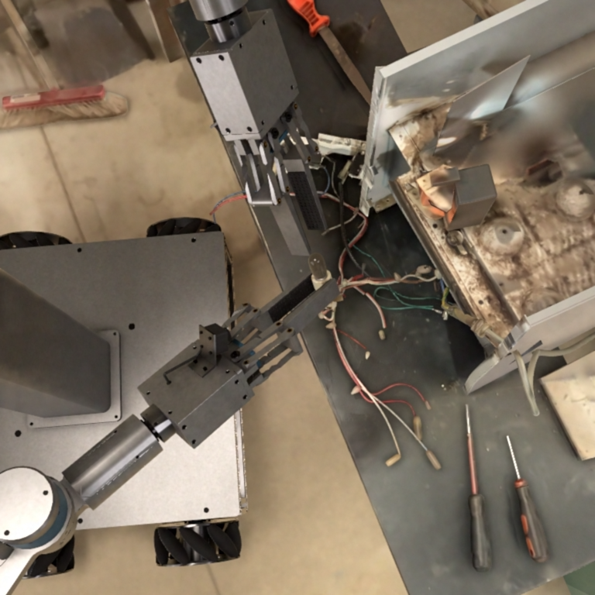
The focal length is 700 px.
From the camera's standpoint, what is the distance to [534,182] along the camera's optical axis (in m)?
0.69

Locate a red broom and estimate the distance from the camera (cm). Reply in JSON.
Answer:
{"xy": [43, 113], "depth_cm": 180.5}

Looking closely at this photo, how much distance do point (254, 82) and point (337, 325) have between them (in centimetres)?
36.3

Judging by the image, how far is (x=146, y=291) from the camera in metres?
1.39

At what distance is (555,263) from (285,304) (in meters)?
0.28

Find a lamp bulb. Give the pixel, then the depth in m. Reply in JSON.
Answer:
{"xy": [321, 269], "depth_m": 0.750}

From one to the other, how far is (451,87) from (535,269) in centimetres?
19.9

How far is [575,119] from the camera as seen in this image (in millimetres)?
702

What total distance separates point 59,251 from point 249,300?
0.47 metres

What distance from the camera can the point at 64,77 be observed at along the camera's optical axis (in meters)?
1.87

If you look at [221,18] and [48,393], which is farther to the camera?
[48,393]

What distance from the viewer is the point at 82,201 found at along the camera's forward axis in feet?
5.83

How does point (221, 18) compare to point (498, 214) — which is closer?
point (221, 18)

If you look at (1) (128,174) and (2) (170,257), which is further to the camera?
(1) (128,174)

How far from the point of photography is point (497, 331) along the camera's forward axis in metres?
0.66

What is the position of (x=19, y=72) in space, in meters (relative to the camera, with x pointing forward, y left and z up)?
(1.877, 0.742, 0.601)

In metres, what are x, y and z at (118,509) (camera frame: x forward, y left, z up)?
(1.284, 0.326, -0.387)

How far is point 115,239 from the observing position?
5.744ft

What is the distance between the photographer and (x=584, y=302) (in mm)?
551

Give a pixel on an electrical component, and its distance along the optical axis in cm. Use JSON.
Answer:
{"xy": [459, 209], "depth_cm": 61.5}
